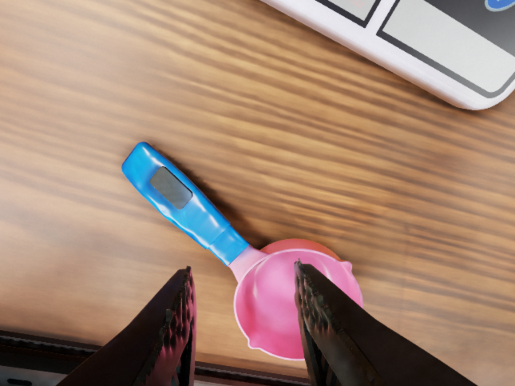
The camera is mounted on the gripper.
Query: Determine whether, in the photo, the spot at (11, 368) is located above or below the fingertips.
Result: below
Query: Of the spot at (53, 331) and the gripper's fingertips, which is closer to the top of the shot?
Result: the gripper's fingertips
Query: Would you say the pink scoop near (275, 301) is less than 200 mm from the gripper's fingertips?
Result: yes
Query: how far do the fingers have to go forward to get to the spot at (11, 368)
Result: 41 mm
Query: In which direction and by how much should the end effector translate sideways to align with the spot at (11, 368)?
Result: left 148 mm
